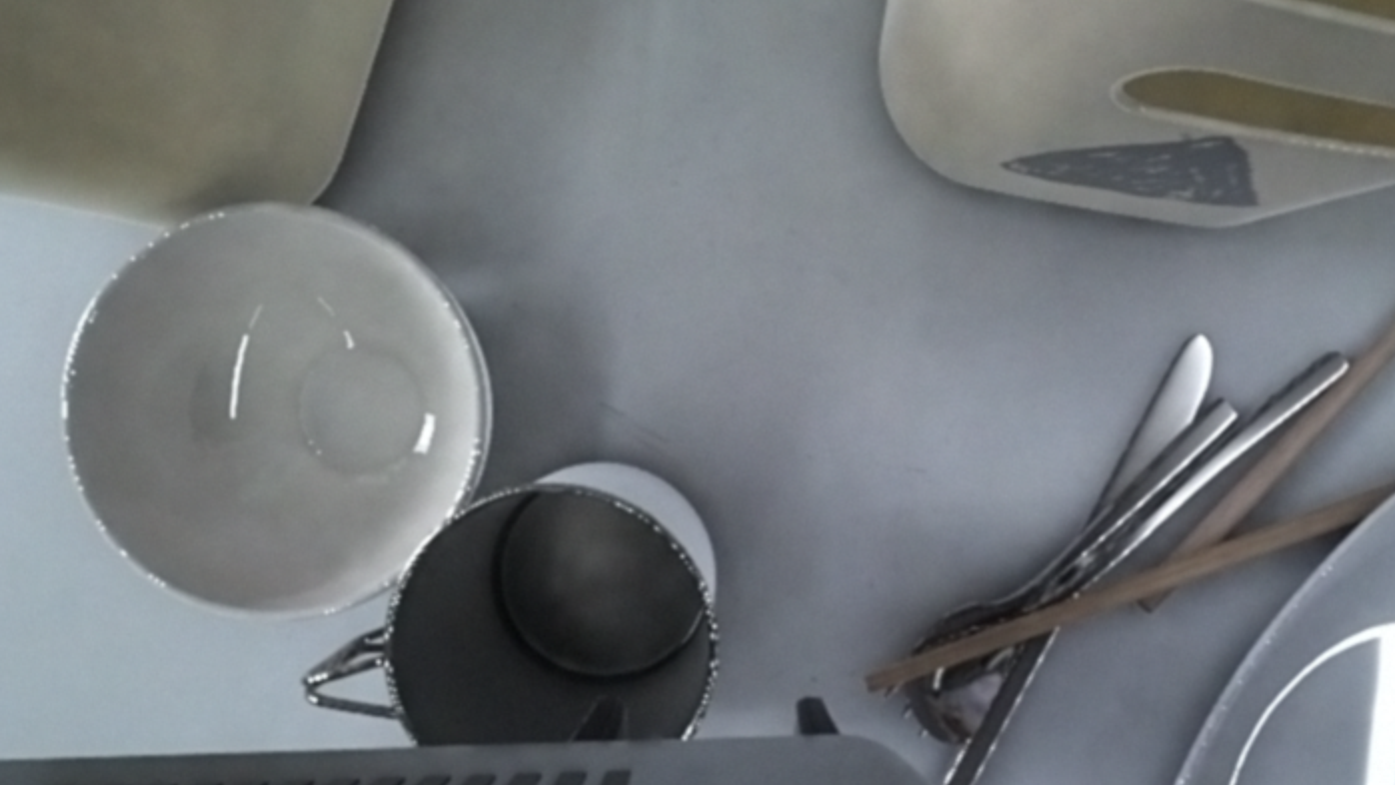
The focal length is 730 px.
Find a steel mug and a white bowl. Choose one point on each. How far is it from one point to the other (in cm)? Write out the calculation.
Steel mug: at (474, 636), depth: about 23.0 cm
White bowl: at (348, 438), depth: about 24.8 cm
Gap in the image plane: about 7.9 cm
Depth gap = 24.8 - 23.0 = 1.8 cm
Distance = sqrt(gap in the image plane^2 + depth gap^2) = sqrt(7.9^2 + 1.8^2) = 8.1 cm
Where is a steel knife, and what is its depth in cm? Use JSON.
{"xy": [1166, 416], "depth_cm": 25.5}
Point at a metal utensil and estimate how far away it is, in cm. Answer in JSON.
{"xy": [950, 626], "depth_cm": 25.6}
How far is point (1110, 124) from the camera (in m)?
0.17
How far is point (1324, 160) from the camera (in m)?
0.17
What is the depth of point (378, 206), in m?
0.25
